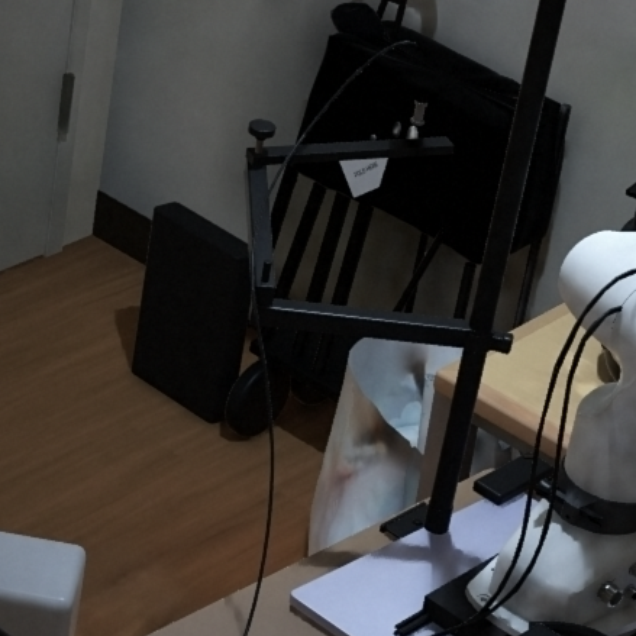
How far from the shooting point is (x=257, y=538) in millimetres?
4197

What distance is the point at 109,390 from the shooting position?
177.71 inches

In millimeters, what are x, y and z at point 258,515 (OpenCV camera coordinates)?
(-101, 335, 4255)

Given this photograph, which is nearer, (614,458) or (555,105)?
(614,458)

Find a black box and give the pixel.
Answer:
(215,265)

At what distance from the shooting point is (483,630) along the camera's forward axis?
269.8 centimetres

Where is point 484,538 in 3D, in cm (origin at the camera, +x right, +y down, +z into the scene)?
(19.0, 25.1, 284.6)

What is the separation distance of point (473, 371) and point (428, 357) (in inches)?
49.90

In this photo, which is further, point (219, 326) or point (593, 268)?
point (219, 326)

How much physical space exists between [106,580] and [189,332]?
57.2 centimetres

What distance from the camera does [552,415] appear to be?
321.5 cm

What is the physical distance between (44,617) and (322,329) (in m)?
0.94

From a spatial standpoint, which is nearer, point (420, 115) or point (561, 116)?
point (420, 115)

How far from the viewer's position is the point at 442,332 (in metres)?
2.70

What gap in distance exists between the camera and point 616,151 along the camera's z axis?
4099mm

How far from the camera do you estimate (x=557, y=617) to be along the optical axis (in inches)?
103.73

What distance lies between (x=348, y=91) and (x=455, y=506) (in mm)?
1340

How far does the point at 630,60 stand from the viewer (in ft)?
13.21
